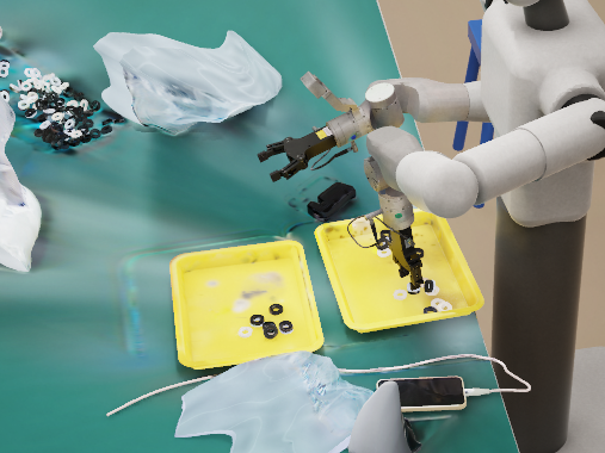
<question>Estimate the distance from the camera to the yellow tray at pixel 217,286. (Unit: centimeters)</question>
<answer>260</answer>
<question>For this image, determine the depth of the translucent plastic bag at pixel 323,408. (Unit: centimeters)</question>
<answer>229</answer>
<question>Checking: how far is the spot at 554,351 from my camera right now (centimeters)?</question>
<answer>268</answer>
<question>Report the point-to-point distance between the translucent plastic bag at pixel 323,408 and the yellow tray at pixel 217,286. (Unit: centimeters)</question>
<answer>41</answer>
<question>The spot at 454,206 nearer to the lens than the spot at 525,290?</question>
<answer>Yes</answer>
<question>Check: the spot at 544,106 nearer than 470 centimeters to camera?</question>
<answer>Yes</answer>
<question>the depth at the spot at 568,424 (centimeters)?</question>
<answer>287</answer>
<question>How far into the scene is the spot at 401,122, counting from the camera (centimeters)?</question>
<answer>270</answer>
